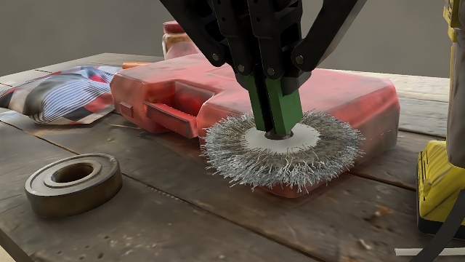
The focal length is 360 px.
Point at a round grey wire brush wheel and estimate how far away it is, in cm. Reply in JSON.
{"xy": [275, 153], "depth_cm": 20.9}
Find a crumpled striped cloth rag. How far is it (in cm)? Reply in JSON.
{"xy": [57, 97], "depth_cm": 77.0}
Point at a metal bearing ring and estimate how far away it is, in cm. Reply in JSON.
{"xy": [83, 172], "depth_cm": 48.6}
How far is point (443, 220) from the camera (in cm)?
32.0
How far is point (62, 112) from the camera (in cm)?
75.2
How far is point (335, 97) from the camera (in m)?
0.442
